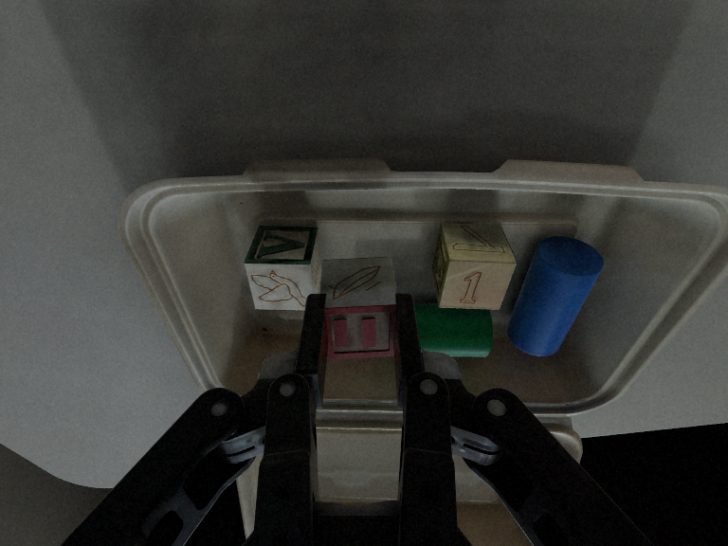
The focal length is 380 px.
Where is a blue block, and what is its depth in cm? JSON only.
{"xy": [541, 293], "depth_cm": 18.5}
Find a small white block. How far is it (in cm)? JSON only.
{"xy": [294, 260], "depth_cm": 17.1}
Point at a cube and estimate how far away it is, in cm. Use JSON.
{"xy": [361, 305], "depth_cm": 14.1}
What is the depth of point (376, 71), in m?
0.155
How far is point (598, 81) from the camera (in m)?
0.156
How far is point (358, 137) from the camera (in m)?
0.172
